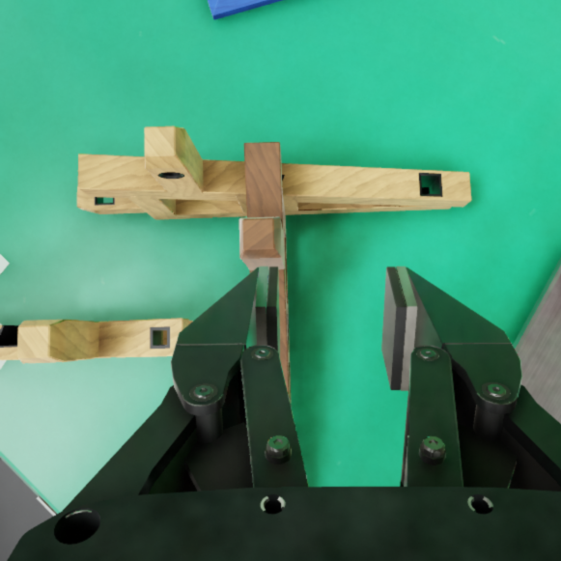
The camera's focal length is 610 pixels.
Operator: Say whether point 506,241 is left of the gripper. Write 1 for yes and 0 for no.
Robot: 0
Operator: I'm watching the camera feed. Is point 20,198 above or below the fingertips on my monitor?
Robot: Point 20,198 appears above the fingertips in the frame.
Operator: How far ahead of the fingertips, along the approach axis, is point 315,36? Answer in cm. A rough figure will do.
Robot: Still 18 centimetres.
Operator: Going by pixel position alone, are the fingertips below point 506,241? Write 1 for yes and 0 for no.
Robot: 1.
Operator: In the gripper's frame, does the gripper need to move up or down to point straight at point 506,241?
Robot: It's down in the gripper's frame.
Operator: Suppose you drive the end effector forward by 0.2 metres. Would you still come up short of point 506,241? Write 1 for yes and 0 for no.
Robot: 0
